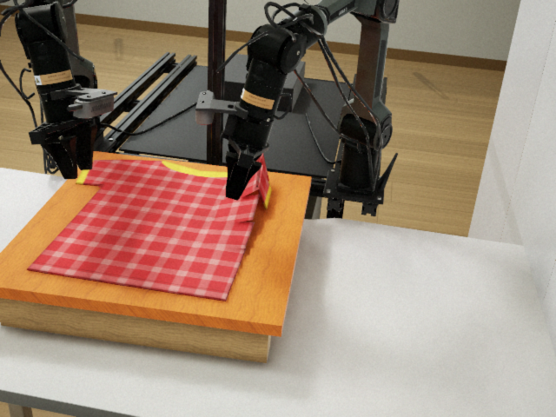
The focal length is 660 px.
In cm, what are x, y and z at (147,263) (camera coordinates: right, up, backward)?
(-20.4, -8.6, -103.5)

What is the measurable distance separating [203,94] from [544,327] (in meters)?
0.69

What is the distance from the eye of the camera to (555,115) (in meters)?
1.24

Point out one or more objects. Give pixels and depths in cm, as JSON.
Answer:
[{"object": "board", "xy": [23, 301], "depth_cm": 100.2}]

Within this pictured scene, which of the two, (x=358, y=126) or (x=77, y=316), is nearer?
(x=77, y=316)

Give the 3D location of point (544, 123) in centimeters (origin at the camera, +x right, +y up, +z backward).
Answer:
(52.5, 16.7, -130.8)

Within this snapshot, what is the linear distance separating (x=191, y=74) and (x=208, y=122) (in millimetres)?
1114

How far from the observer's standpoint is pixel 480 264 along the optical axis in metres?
1.27

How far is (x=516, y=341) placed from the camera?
3.545 ft

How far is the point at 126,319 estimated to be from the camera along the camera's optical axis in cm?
99.2

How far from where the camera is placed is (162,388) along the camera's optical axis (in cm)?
94.0

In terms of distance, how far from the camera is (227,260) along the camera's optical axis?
1.06 m

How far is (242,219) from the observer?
1141 millimetres

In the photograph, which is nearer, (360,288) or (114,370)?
(114,370)

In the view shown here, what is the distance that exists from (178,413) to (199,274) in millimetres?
213

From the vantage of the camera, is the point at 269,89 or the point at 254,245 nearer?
the point at 269,89

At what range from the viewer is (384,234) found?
134.6 cm

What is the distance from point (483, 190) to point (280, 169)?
672 mm
